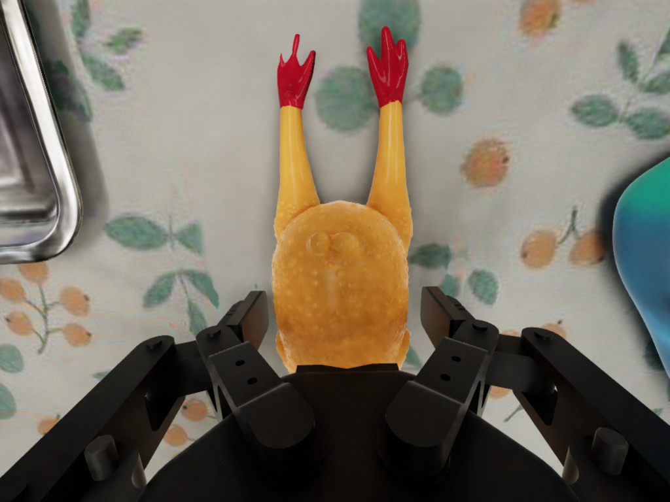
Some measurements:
Q1. Camera distance of the yellow rubber chicken @ (366,284) (cm)? Format: JSON
A1. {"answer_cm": 10.1}

Q2. Does the camera see the surface at (458,225) from a shorter distance than the surface at (271,372)? Format: JSON
A2. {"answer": false}

Q3. Give the depth of the surface at (234,476) relative to the camera. (Unit: cm) Format: JSON
A3. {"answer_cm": 5.4}

Q4. The surface at (509,385) or the surface at (241,164): which one is nearer the camera? Format: JSON
A4. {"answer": "surface at (509,385)"}

Q5. What's the camera's distance to the surface at (483,385) (cm)? Format: JSON
A5. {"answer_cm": 8.3}

Q6. what is distance of the surface at (371,257) to the camera
(Unit: cm) Format: JSON
A6. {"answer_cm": 10.2}

Q7. How far would I have to move to get from the surface at (241,164) to the yellow rubber chicken @ (366,284) in a straight line (cm)? Format: JSON
A7. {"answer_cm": 9.9}

